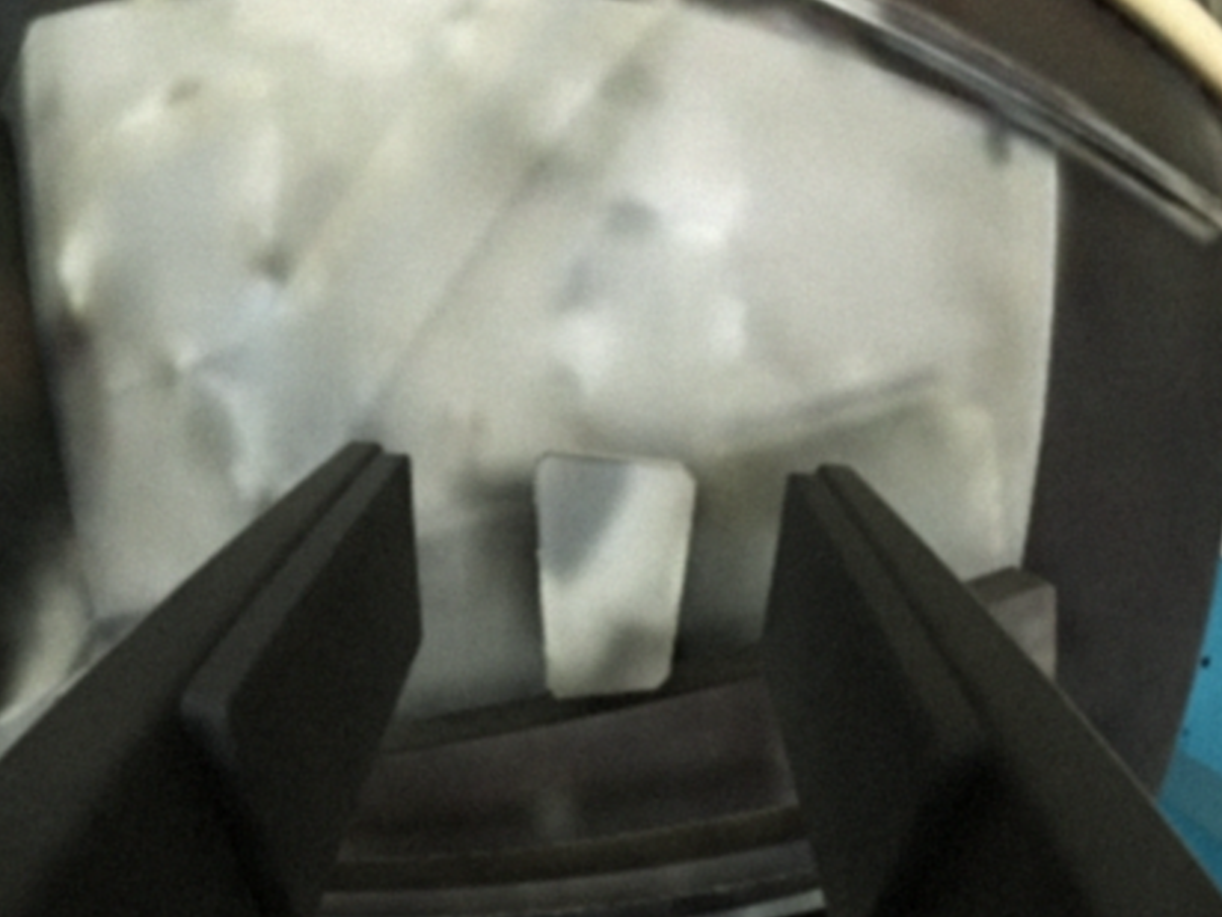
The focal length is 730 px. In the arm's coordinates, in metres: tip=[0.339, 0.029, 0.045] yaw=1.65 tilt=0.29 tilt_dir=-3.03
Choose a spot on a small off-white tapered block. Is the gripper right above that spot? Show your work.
Small off-white tapered block: at (606, 511)
Going straight down, the gripper lands at: (598, 529)
Gap right in the picture ≈ 0.000 m
Gap up in the picture ≈ 0.002 m
Picture right, in the arm's axes = (cos(yaw), sin(yaw)) = (cos(1.65), sin(1.65)) = (-0.079, 0.997)
Picture up, in the arm's axes = (-sin(yaw), cos(yaw)) = (-0.997, -0.079)
Move = gap right × picture right + gap up × picture up = 0.000 × (-0.079, 0.997) + 0.002 × (-0.997, -0.079) = (-0.002, 0.000) m
Goal = tip + move = (0.339, 0.029) + (-0.002, 0.000) = (0.337, 0.029) m
Distance to move = √((-0.002)² + 0.000²) = 0.002 m
Lined up (within 0.02 m)? 0.002 < 0.02, so yes
